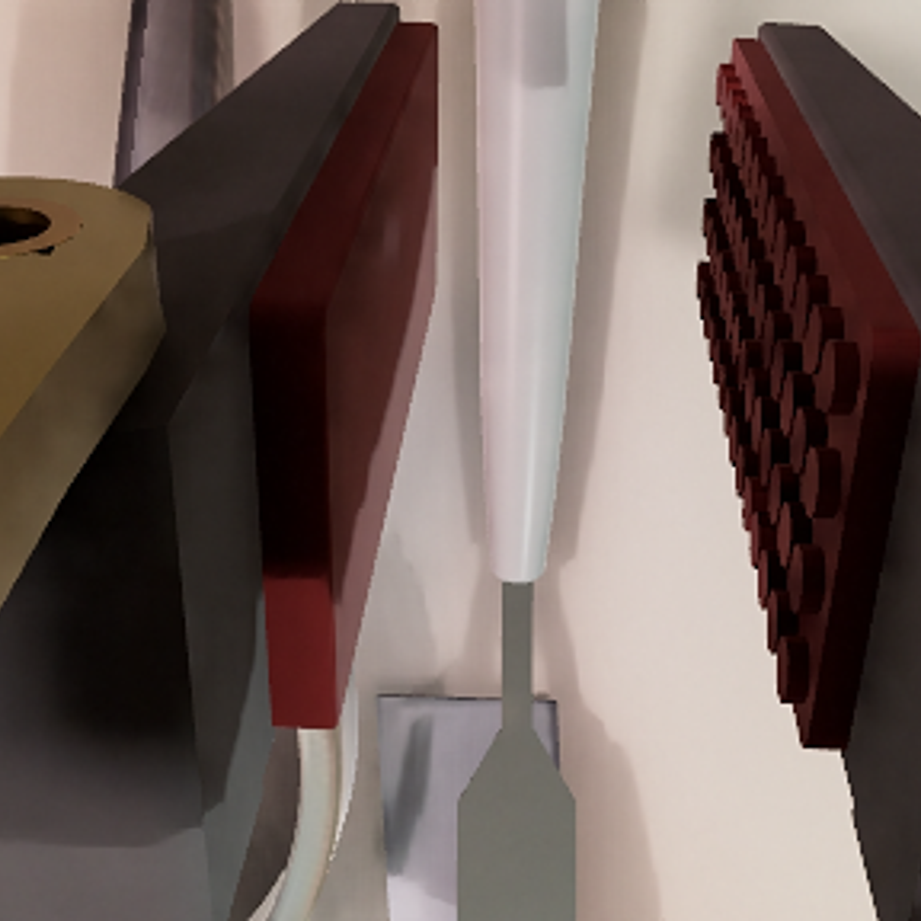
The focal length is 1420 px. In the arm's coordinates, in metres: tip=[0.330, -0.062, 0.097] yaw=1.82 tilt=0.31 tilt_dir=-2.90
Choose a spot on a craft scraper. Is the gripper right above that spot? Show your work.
Craft scraper: at (535, 174)
Where the gripper would land: (564, 181)
Gap right in the image ≈ -0.003 m
Gap up in the image ≈ 0.001 m
Image right, in the arm's axes = (cos(yaw), sin(yaw)) = (cos(1.82), sin(1.82)) = (-0.247, 0.969)
Image up, in the arm's axes = (-sin(yaw), cos(yaw)) = (-0.969, -0.247)
Move = gap right × image right + gap up × image up = -0.003 × (-0.247, 0.969) + 0.001 × (-0.969, -0.247) = (0.000, -0.003) m
New position = tip + move = (0.330, -0.062) + (0.000, -0.003) = (0.330, -0.065) m
Length of the move = √(0.000² + (-0.003)²) = 0.003 m
Lined up (within 0.02 m)? 0.003 < 0.02, so yes
